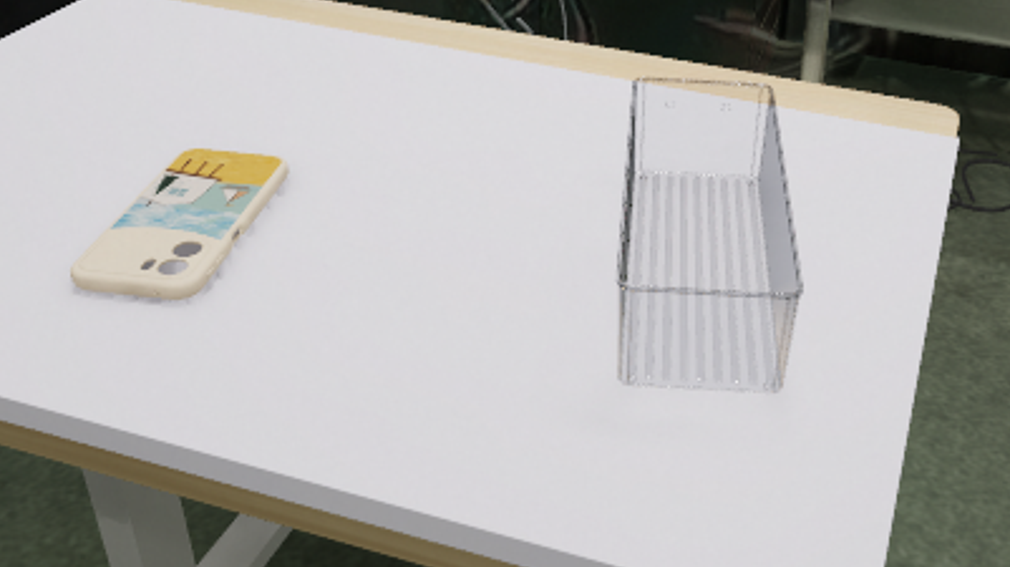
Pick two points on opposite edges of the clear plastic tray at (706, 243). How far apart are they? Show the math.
Actual size: about 10.6 cm
Edges: (620, 230), (795, 239)
Apparent size = sqrt((795 - 620)^2 + (239 - 230)^2) = 175 px
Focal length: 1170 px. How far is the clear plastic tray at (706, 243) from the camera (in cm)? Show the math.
Distance = focal length * actual size / apparent size = 1170 * 10.6 / 175 = 70.9 cm
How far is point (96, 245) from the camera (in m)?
0.72
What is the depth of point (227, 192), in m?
0.78
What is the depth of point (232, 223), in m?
0.75
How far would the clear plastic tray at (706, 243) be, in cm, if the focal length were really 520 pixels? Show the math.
Distance = focal length * actual size / apparent size = 520 * 10.6 / 175 = 31.5 cm
